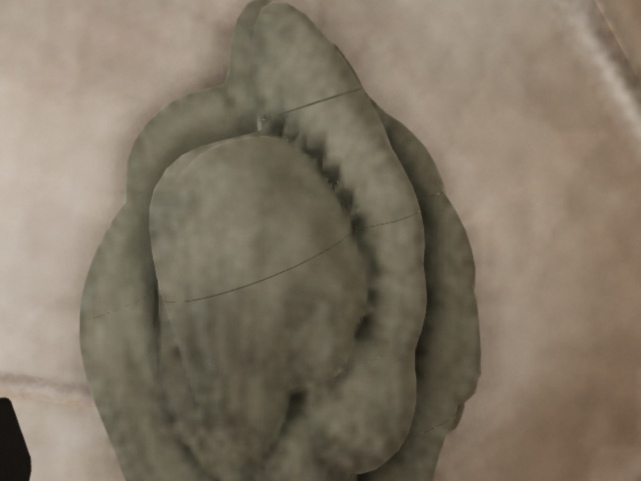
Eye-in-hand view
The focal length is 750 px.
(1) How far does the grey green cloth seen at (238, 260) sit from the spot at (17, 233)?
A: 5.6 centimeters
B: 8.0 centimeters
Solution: B
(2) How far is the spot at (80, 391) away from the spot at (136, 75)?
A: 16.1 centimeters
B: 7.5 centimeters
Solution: B
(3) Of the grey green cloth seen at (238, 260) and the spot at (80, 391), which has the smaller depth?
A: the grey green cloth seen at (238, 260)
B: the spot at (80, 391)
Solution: A
